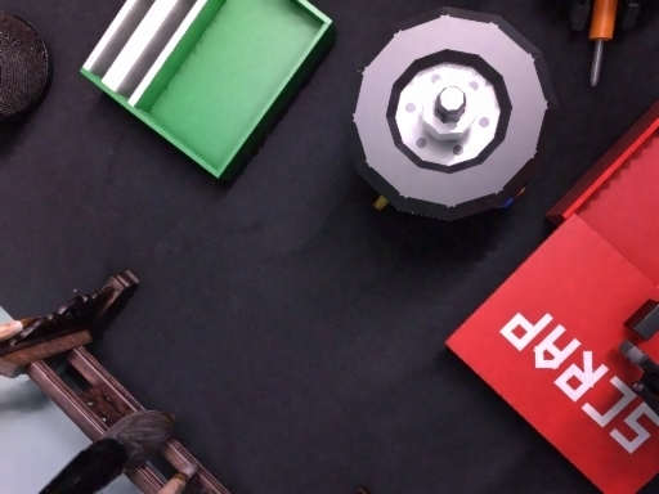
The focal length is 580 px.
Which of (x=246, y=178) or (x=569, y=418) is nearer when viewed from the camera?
(x=569, y=418)

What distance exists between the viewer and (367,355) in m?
0.450

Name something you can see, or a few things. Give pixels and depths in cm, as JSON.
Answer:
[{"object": "dark brown brush rack", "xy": [37, 346], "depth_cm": 39.2}, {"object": "green keep bin", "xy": [242, 71], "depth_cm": 43.8}, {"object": "wheel", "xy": [408, 158], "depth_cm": 32.2}, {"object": "large thick brush", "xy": [137, 441], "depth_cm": 35.4}]

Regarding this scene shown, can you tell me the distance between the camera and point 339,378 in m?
0.455

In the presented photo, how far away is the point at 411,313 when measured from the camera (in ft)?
1.457

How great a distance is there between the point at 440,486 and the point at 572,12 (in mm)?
362

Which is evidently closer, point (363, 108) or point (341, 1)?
point (363, 108)

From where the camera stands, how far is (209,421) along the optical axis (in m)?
0.472

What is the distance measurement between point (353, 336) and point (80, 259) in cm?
23.5

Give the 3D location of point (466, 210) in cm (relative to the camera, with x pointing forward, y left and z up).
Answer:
(32.4, -7.7, 2.0)

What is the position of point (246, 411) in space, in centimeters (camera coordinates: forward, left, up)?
(46.7, 6.7, -13.2)

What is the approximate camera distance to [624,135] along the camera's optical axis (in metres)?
0.411

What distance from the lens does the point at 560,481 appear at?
434 millimetres

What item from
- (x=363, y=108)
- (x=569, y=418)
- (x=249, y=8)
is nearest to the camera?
(x=363, y=108)

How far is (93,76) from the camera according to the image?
42.9 cm

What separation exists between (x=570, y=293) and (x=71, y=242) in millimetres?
387

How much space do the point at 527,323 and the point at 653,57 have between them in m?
0.212

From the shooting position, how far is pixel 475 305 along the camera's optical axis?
1.434 feet
